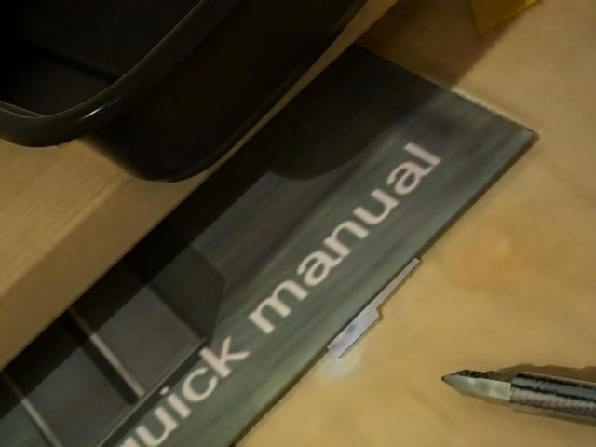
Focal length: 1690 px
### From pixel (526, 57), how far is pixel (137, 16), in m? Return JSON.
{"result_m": 0.12}

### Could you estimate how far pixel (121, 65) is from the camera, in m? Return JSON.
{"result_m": 0.48}

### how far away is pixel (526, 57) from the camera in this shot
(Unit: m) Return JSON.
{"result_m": 0.45}

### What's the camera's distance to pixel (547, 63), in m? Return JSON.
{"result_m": 0.44}

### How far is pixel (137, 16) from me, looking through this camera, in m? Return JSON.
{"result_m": 0.50}

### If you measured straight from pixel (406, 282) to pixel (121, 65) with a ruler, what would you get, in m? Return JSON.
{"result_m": 0.12}

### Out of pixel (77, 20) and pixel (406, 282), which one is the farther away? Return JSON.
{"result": "pixel (77, 20)"}

